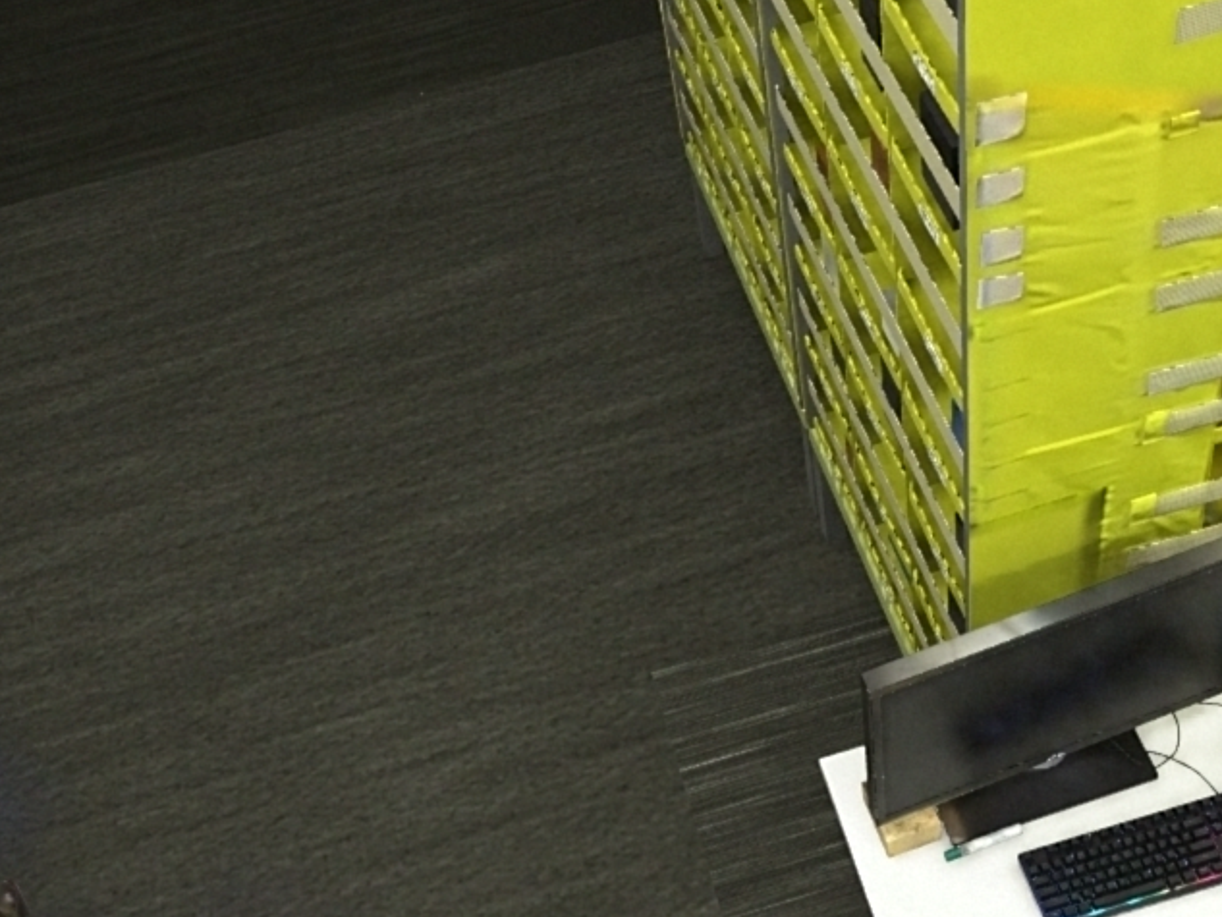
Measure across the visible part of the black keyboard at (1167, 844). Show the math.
Actual size: about 13.2 cm
Endpoints: (1157, 811), (1183, 897)
Size in the image = sqrt((1183 - 1157)^2 + (897 - 811)^2) = 90 px
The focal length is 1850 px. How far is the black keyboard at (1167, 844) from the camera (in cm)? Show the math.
Distance = focal length * actual size / size in the image = 1850 * 13.2 / 90 = 271.3 cm
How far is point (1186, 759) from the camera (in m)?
2.938
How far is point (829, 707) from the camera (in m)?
3.912
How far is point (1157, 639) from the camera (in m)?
2.681
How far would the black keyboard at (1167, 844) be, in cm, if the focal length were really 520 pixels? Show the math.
Distance = focal length * actual size / size in the image = 520 * 13.2 / 90 = 76.3 cm
